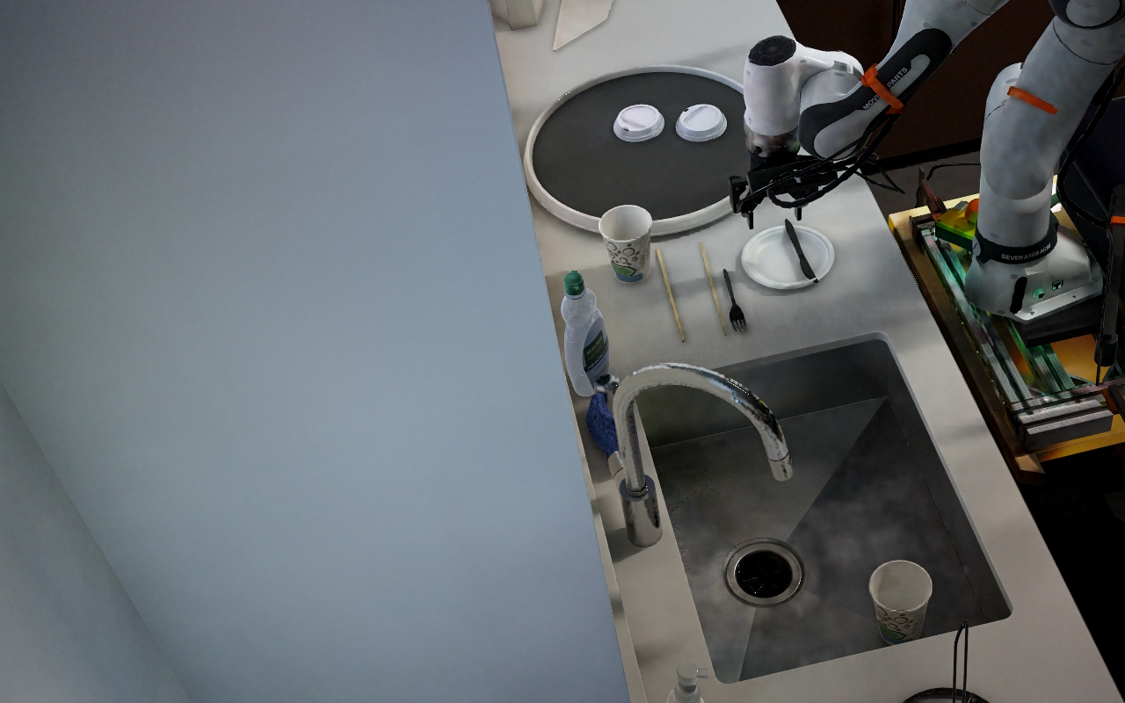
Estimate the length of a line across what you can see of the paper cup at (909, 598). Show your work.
Physical span ≈ 8.3 cm
Edges: (875, 608), (931, 593)
Span in pixels = √((931 - 875)² + (608 - 593)²) = 58 px
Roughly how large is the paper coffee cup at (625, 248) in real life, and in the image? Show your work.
Physical span ≈ 13.4 cm
Edges: (625, 204), (625, 284)
Span in pixels = 284 - 204 = 80 px
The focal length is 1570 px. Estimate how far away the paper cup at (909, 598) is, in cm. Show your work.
Depth = focal length × physical span / span in pixels = 1570 × 8.3 / 58 = 224.7 cm
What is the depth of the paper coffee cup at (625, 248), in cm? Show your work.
Depth = focal length × physical span / span in pixels = 1570 × 13.4 / 80 = 263.0 cm
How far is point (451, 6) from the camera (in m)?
1.067
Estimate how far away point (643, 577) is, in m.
2.226
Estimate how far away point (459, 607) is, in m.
1.558
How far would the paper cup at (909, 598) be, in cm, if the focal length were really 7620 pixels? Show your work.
Depth = focal length × physical span / span in pixels = 7620 × 8.3 / 58 = 1090.4 cm
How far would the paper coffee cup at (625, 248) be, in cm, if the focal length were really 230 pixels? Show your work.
Depth = focal length × physical span / span in pixels = 230 × 13.4 / 80 = 38.5 cm
